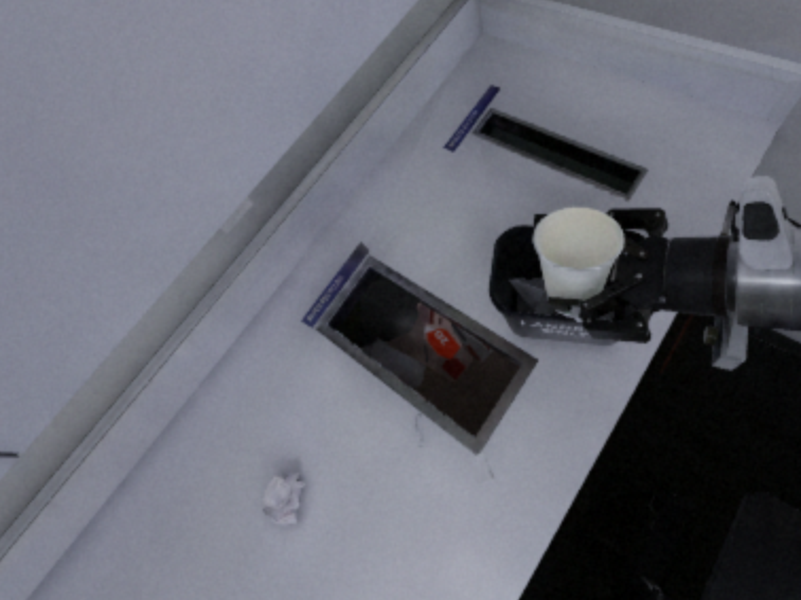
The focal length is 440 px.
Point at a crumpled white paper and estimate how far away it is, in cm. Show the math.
Pixel: (289, 492)
Edge pixels: (276, 523), (287, 475)
Apparent size = √((287 - 276)² + (523 - 475)²) = 49 px
True size ≈ 6.6 cm
Depth = focal length · true size / apparent size = 440 · 6.6 / 49 = 59.3 cm
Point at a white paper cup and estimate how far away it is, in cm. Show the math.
Pixel: (562, 253)
Edge pixels: (578, 207), (578, 298)
Apparent size = 298 - 207 = 91 px
True size ≈ 9.9 cm
Depth = focal length · true size / apparent size = 440 · 9.9 / 91 = 47.9 cm
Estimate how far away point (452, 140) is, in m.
0.87
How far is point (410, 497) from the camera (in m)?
0.63
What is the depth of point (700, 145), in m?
0.75
